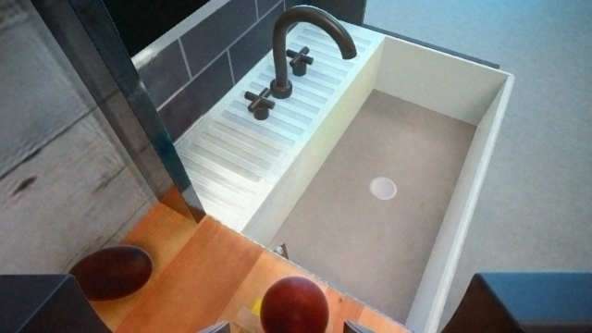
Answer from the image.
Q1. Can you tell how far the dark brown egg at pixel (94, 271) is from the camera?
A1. about 238 millimetres

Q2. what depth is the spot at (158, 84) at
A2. about 301 millimetres

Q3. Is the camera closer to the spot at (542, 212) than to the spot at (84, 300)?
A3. nope

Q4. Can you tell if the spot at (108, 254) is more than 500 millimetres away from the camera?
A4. nope

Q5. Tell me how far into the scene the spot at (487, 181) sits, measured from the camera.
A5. about 975 millimetres

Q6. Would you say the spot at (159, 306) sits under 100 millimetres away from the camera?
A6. nope

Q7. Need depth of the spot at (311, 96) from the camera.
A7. about 399 millimetres

